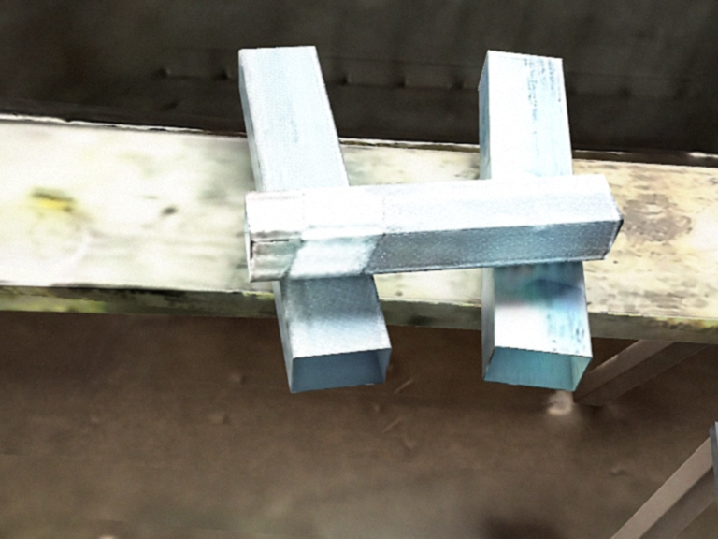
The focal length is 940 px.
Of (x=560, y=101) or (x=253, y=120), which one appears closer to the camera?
(x=253, y=120)

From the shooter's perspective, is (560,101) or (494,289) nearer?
(494,289)

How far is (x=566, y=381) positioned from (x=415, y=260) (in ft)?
0.516

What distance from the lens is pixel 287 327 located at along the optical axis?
0.712 m

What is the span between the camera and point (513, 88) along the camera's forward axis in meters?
0.911

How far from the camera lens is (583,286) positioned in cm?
76.3

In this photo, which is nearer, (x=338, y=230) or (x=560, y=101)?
(x=338, y=230)

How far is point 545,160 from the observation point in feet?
2.794

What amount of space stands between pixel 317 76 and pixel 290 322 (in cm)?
29.0

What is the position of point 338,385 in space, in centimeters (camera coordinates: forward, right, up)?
(73.9, -1.6, -9.1)

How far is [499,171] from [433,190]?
0.378 feet

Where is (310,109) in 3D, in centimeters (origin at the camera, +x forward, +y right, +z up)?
(86.5, -4.4, 14.7)

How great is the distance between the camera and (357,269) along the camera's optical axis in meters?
0.739

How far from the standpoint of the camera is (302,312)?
720 mm

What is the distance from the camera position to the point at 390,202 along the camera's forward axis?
73.3 centimetres

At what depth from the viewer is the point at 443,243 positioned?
0.731 metres

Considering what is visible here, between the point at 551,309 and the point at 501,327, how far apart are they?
0.152 ft

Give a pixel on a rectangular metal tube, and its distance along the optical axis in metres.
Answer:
(517, 322), 0.734 metres
